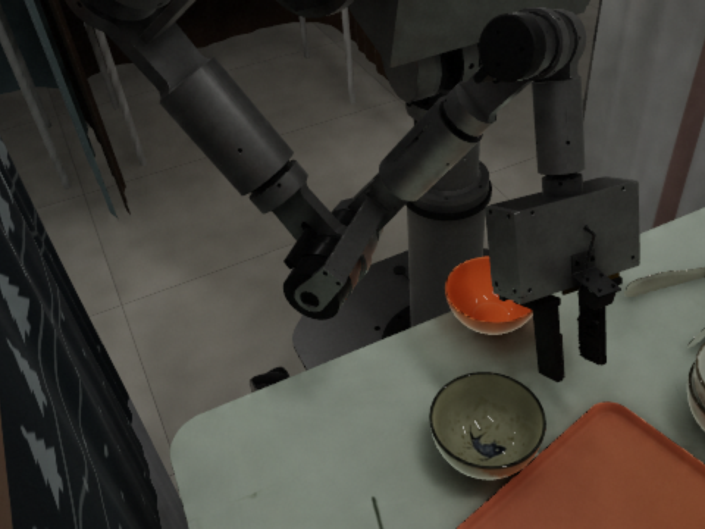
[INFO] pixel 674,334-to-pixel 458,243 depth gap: 303 mm.
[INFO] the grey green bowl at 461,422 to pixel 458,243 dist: 436 mm.
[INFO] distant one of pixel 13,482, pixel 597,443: Pixel 597,443.
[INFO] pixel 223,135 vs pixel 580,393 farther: Pixel 580,393.
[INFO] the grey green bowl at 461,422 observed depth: 740 mm.
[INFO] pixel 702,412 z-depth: 672 mm.
